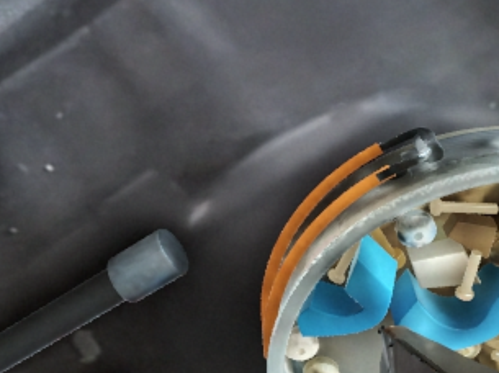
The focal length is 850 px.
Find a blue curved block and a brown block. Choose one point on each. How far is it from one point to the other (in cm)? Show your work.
Blue curved block: pixel (342, 305), depth: about 28.9 cm
Brown block: pixel (473, 228), depth: about 28.0 cm
Offset across the image: about 5.0 cm
Depth offset = 28.9 - 28.0 = 0.9 cm
Total distance = sqrt(offset across the image^2 + depth offset^2) = sqrt(5.0^2 + 0.9^2) = 5.1 cm
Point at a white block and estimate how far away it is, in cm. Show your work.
Pixel: (449, 256)
Edge pixels: (435, 241), (445, 286)
Apparent size = sqrt((445 - 435)^2 + (286 - 241)^2) = 46 px
Real size: about 1.5 cm
Depth = focal length * real size / apparent size = 850 * 1.5 / 46 = 27.7 cm
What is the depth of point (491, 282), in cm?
28.7
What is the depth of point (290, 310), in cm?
25.7
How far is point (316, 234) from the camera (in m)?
0.259
